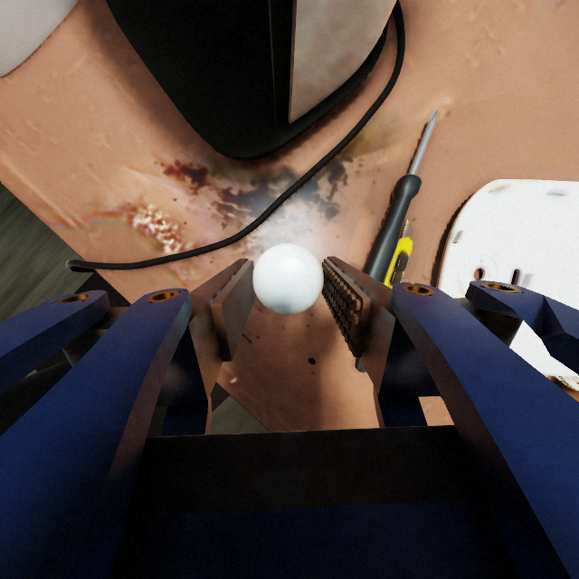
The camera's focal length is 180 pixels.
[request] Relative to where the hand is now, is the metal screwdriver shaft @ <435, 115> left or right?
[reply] right
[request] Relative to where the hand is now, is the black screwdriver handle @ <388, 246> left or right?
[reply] right
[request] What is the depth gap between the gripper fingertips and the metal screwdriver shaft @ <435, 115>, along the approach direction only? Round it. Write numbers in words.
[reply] eleven centimetres
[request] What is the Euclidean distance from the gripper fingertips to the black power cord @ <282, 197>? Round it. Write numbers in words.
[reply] eleven centimetres
